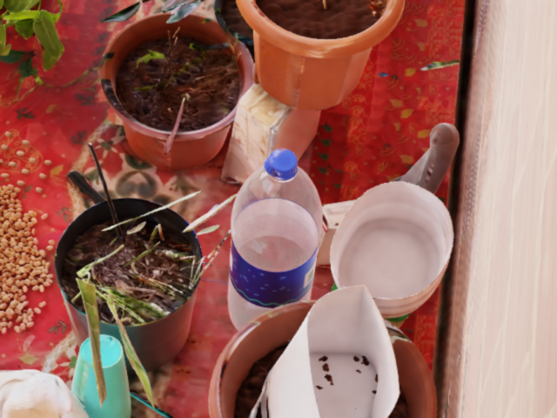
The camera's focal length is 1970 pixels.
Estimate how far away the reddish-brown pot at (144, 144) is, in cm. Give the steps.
Real span: about 18.6 cm
Opposite edges: (136, 153), (204, 16)
Span in pixels = sqrt((204 - 136)^2 + (153 - 16)^2) = 153 px
Depth = focal length * real span / span in pixels = 1970 * 18.6 / 153 = 239.5 cm
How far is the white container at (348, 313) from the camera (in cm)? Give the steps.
Real span: about 12.0 cm
Opposite edges: (283, 351), (394, 351)
Span in pixels = 394 - 283 = 111 px
Depth = focal length * real span / span in pixels = 1970 * 12.0 / 111 = 213.0 cm
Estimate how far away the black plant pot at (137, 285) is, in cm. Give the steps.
Real span: about 16.3 cm
Opposite edges: (54, 262), (193, 309)
Span in pixels = sqrt((193 - 54)^2 + (309 - 262)^2) = 147 px
Depth = focal length * real span / span in pixels = 1970 * 16.3 / 147 = 218.4 cm
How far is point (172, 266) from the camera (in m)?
2.218
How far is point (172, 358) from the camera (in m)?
2.275
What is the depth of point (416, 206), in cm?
221.3
